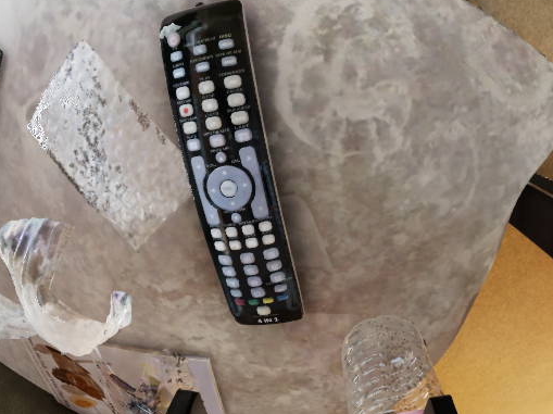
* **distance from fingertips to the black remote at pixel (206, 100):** 15 centimetres.
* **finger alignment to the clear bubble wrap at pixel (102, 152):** 14 centimetres left / 6 centimetres up.
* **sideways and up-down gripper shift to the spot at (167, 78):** 8 centimetres left / 10 centimetres up.
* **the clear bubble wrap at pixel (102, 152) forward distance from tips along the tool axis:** 11 centimetres.
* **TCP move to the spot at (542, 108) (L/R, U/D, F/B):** 16 centimetres right / 8 centimetres up / 14 centimetres forward.
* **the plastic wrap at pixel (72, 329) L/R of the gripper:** Left.
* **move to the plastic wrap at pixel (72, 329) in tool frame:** 16 centimetres left / 4 centimetres down / 6 centimetres forward.
